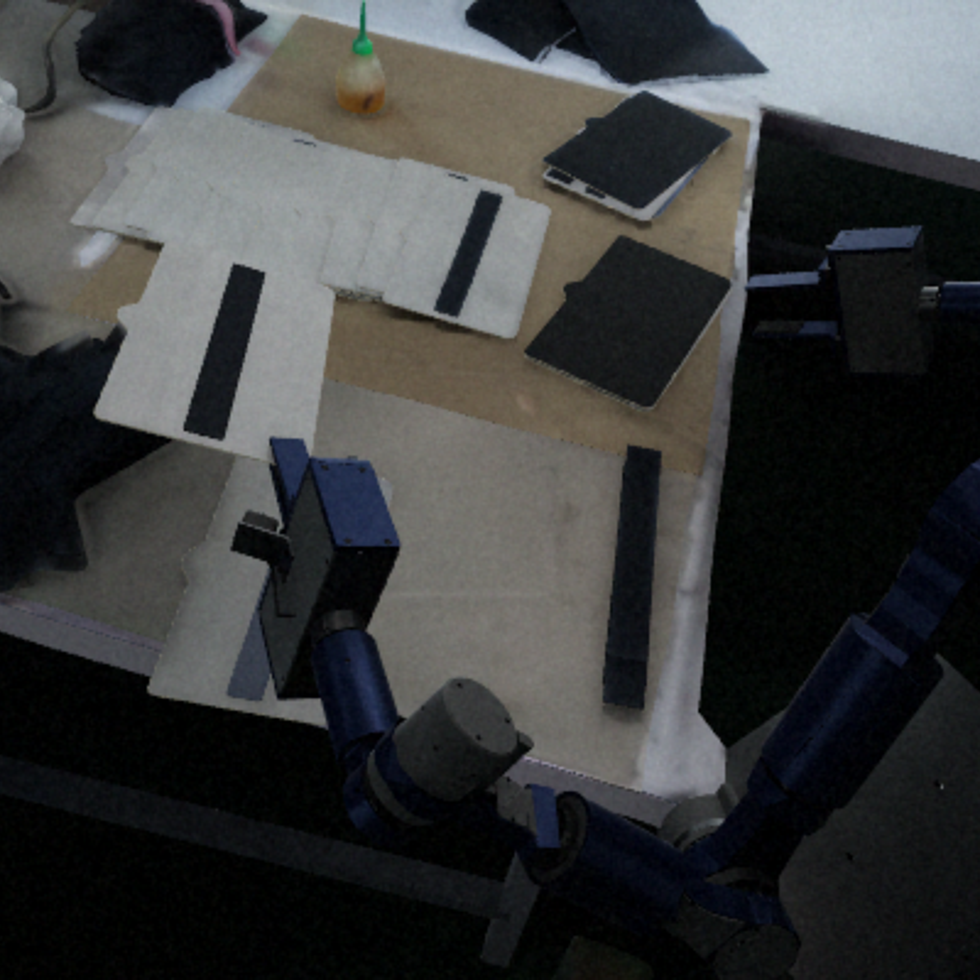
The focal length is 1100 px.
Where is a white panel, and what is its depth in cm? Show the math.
Location: (476, 253)
Endpoints: (399, 234), (533, 273)
Apparent size = √((533 − 399)² + (273 − 234)²) = 140 px
Real size ≈ 17.2 cm
Distance from the camera = focal length × real size ÷ apparent size = 1100 × 17.2 ÷ 140 = 135.1 cm
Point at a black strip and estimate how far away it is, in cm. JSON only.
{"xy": [638, 520], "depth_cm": 109.7}
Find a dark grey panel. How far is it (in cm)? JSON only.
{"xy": [643, 150], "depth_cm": 155.2}
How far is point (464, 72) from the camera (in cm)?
166.1
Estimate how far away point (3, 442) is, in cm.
102.0
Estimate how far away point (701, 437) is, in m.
1.207
